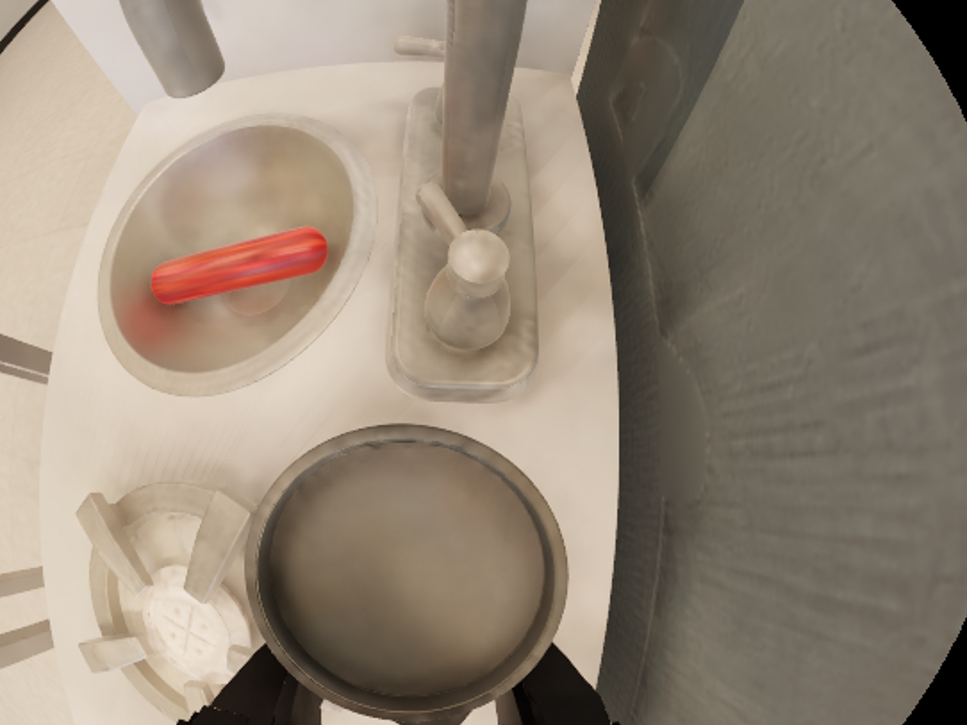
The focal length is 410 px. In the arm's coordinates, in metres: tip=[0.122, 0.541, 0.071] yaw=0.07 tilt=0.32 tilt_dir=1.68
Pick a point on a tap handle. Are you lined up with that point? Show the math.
Tap handle: pixel (480, 316)
Spot straight below the gripper: (417, 597)
Offset right in the image ~ 0.021 m
Offset up in the image ~ 0.098 m
Image right, in the arm's axes = (cos(yaw), sin(yaw)) = (cos(0.07), sin(0.07)) = (0.998, 0.070)
Image up, in the arm's axes = (-sin(yaw), cos(yaw)) = (-0.070, 0.998)
Move = offset right * image right + offset up * image up = 0.021 * (0.998, 0.070) + 0.098 * (-0.070, 0.998) = (0.014, 0.099) m
New position = tip + move = (0.122, 0.541) + (0.014, 0.099) = (0.136, 0.640) m
Distance to move = sqrt(0.014**2 + 0.099**2) = 0.100 m
Lined up (within 0.02 m)? 0.100 >= 0.02, so no
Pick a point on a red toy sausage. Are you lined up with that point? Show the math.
Red toy sausage: pixel (254, 263)
Spot straight below the gripper: (417, 597)
Offset right in the image ~ -0.082 m
Offset up in the image ~ 0.147 m
Image right, in the arm's axes = (cos(yaw), sin(yaw)) = (cos(0.07), sin(0.07)) = (0.998, 0.070)
Image up, in the arm's axes = (-sin(yaw), cos(yaw)) = (-0.070, 0.998)
Move = offset right * image right + offset up * image up = -0.082 * (0.998, 0.070) + 0.147 * (-0.070, 0.998) = (-0.092, 0.141) m
New position = tip + move = (0.122, 0.541) + (-0.092, 0.141) = (0.030, 0.682) m
Distance to move = sqrt((-0.092)**2 + 0.141**2) = 0.168 m
Lined up (within 0.02 m)? 0.168 >= 0.02, so no
